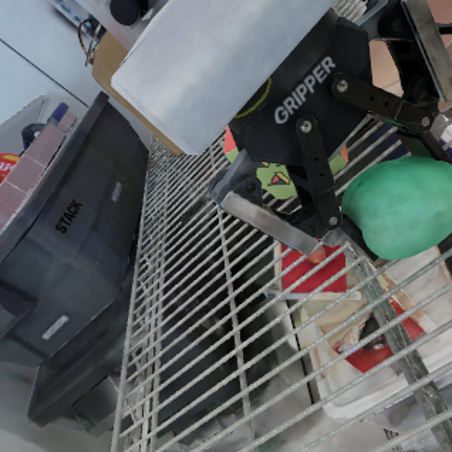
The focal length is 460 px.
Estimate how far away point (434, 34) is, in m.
0.223
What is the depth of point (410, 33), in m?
0.224
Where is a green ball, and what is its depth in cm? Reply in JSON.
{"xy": [410, 189], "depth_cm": 24.6}
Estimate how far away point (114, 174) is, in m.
1.080
